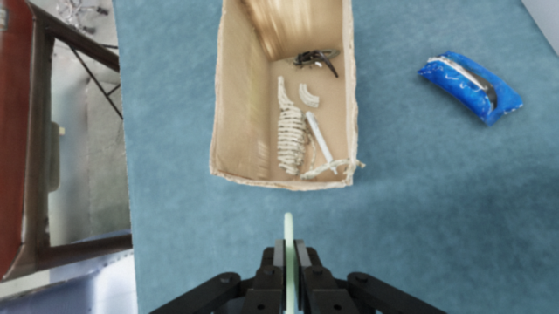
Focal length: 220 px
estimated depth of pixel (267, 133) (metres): 0.357
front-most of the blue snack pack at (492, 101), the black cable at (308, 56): blue snack pack
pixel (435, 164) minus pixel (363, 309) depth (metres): 0.212
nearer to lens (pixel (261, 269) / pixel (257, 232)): pixel (261, 269)
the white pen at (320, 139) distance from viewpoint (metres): 0.335
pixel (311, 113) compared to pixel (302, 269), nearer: pixel (302, 269)
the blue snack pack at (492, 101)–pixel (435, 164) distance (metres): 0.096
